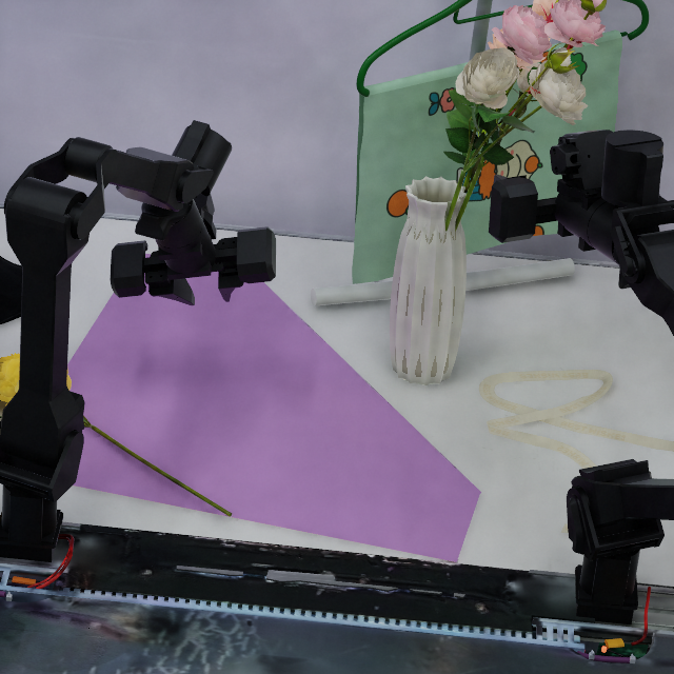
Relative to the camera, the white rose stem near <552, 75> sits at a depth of 2.9 m.
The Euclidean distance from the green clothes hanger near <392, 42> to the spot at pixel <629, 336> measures 0.5 m.
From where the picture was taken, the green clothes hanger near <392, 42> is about 3.1 m away.
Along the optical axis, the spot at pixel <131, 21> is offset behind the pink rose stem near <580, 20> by 0.5 m.
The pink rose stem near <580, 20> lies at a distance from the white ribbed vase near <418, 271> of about 0.4 m.
